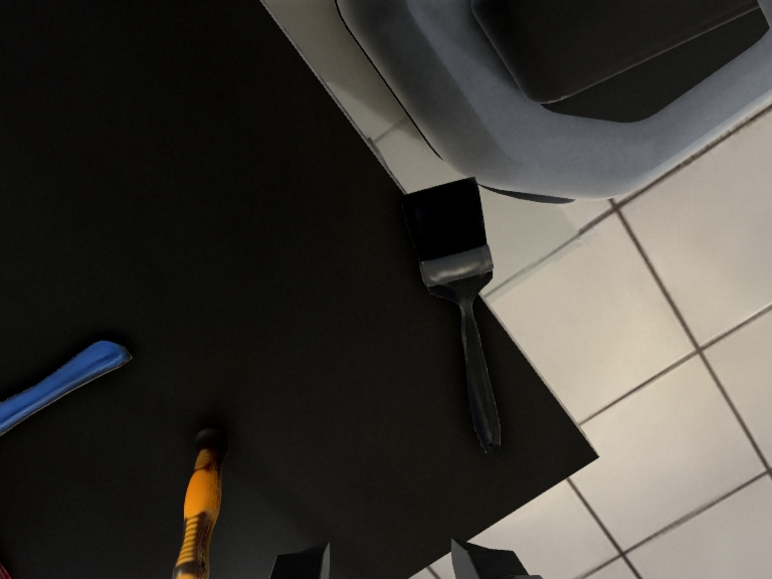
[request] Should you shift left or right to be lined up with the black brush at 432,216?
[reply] right
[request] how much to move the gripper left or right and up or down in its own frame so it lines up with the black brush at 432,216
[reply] right: 0.9 in / up: 4.5 in
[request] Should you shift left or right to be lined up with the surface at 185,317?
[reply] left
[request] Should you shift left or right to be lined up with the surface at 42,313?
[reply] left
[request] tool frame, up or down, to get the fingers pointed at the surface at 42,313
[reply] up
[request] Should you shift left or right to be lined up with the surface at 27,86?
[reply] left
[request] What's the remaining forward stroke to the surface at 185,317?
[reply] 4.1 in
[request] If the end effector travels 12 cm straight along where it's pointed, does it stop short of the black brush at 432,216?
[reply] no
